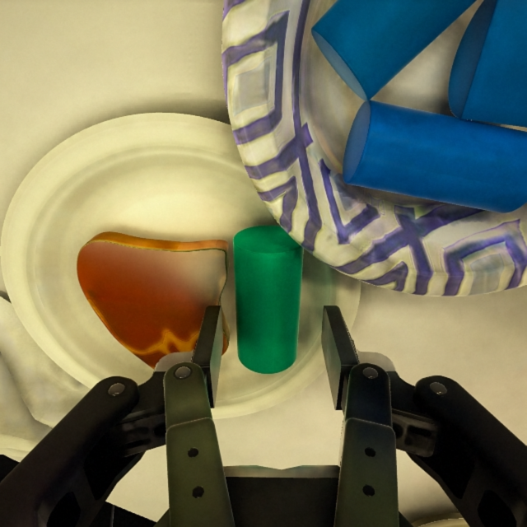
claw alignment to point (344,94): Right 2.6 centimeters, then up 9.1 centimeters.
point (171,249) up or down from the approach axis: Up.
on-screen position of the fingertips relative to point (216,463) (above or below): Above.
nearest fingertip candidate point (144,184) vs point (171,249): Point (171,249).
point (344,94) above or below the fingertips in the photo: Above.
